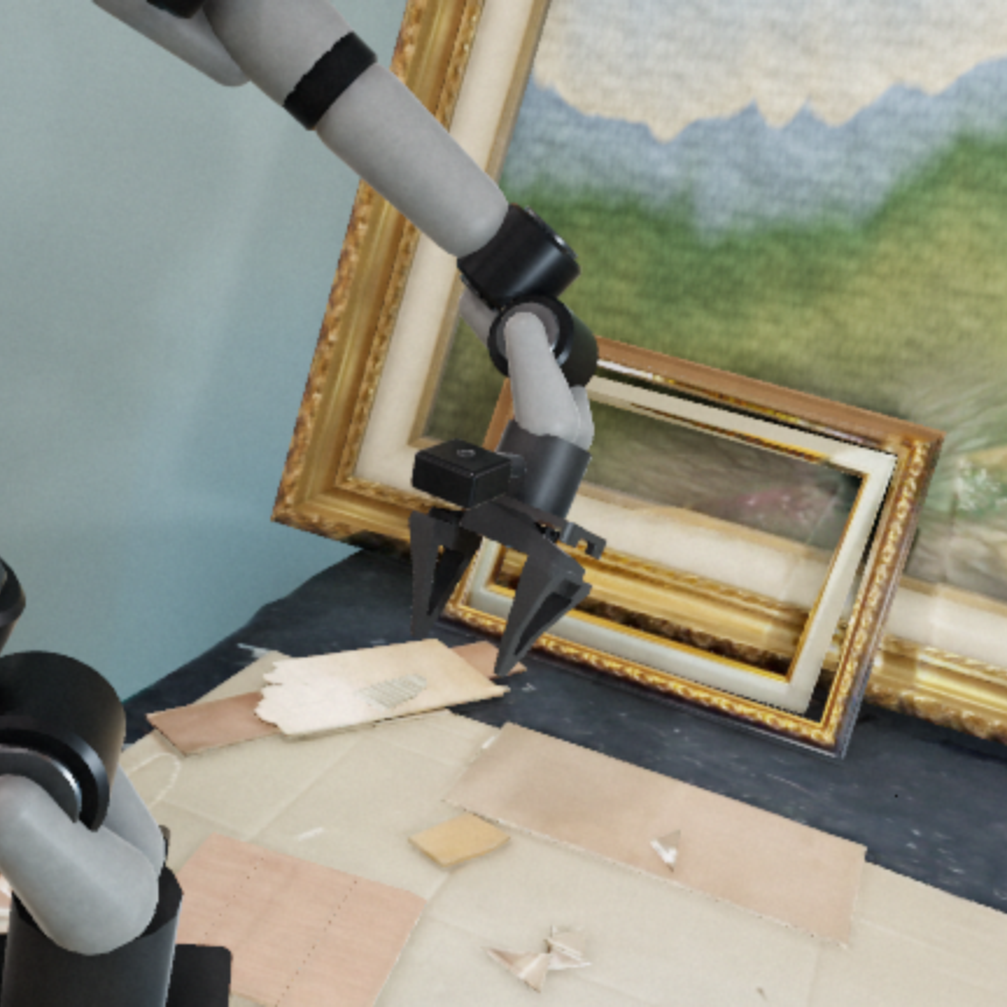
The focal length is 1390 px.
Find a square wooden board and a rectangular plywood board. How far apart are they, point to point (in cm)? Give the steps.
Square wooden board: at (360, 933), depth: about 78.6 cm
Rectangular plywood board: at (637, 807), depth: about 98.6 cm
Difference in the image plane: about 16.1 cm
Depth difference = 98.6 - 78.6 = 20.0 cm
Total distance = sqrt(difference in the image plane^2 + depth difference^2) = sqrt(16.1^2 + 20.0^2) = 25.7 cm
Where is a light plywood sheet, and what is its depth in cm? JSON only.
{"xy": [311, 700], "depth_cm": 100.8}
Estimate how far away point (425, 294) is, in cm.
127.4
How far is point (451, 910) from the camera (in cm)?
83.2
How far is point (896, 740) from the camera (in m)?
1.211
